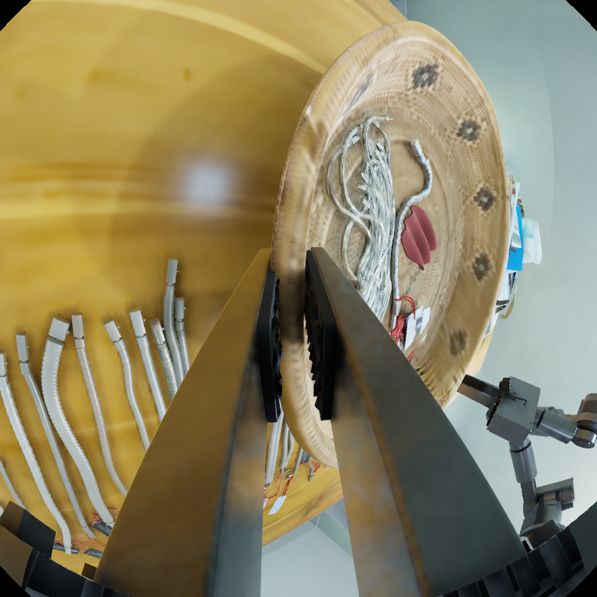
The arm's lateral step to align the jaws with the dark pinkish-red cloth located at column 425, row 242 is 10cm right.
